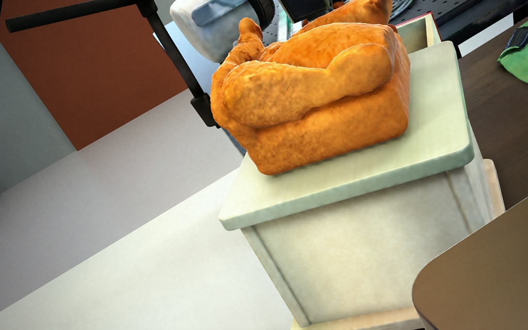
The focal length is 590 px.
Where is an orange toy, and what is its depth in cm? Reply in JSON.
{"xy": [356, 66], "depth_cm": 29.8}
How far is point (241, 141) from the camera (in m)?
0.340
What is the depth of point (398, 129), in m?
0.317
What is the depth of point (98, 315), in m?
2.047
